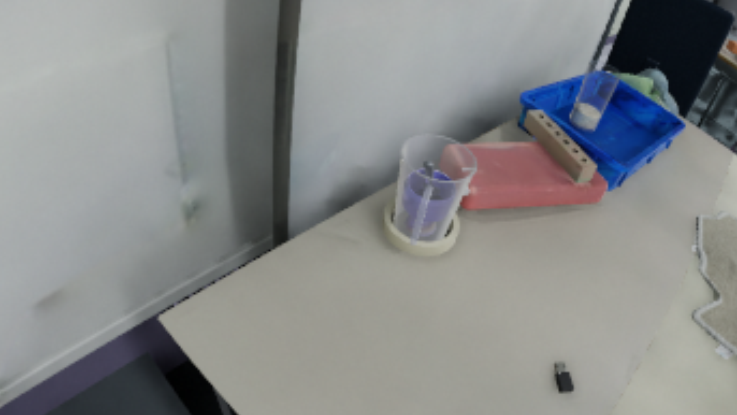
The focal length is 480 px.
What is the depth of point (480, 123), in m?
1.028
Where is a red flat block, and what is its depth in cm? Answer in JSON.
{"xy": [501, 170], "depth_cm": 66.8}
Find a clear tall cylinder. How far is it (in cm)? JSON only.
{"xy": [594, 80], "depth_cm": 82.1}
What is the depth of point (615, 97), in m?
1.011
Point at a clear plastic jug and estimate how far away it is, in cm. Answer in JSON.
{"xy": [420, 194], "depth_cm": 53.0}
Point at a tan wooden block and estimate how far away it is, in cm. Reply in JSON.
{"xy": [583, 170], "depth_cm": 66.7}
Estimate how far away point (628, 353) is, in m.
0.525
